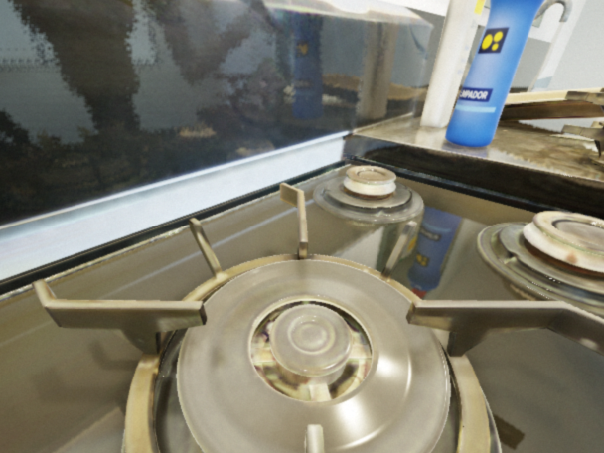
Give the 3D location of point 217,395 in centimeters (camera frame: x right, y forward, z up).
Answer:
(-3.8, 11.6, -7.6)

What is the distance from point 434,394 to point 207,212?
0.294m

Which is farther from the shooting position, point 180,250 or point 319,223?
point 319,223

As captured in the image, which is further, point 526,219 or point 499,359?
point 526,219

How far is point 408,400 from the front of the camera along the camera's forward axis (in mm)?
117

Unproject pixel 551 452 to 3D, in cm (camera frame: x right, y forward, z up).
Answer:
(12.3, 13.1, -11.2)

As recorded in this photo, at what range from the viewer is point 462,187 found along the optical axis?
44.7cm

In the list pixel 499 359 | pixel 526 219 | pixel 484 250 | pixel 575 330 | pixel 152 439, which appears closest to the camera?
pixel 152 439

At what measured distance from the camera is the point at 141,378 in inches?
5.38

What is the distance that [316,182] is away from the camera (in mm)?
444

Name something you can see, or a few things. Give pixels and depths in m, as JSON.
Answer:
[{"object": "blue cleaner bottle", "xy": [510, 27], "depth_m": 0.376}, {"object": "white bottle", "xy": [437, 110], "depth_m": 0.553}]

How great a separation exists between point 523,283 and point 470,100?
0.300 metres

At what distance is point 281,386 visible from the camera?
132 mm

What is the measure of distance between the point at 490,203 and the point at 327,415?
14.97 inches

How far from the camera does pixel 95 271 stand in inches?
9.68

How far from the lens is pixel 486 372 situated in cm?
16.7

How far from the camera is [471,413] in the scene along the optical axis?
12.9 centimetres

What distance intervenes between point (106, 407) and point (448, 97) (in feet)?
2.133
